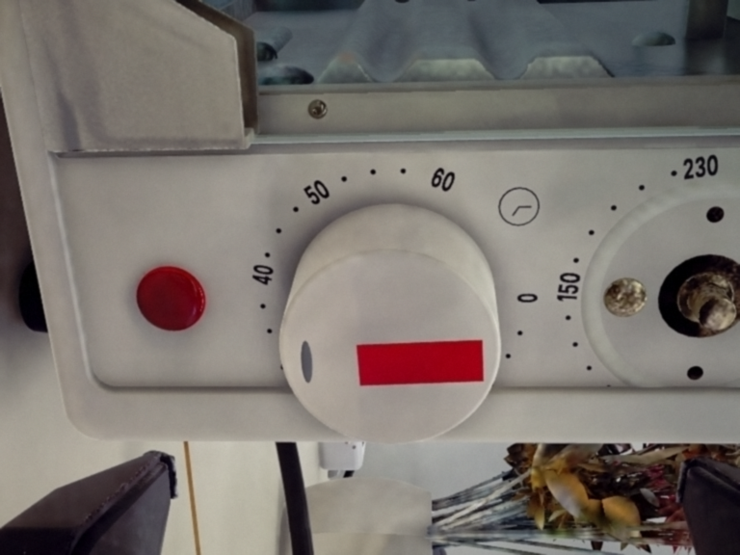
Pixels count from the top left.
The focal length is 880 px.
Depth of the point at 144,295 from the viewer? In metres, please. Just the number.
0.152
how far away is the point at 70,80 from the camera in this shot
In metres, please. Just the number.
0.137
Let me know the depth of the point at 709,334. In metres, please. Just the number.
0.151
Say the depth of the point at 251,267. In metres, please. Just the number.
0.151
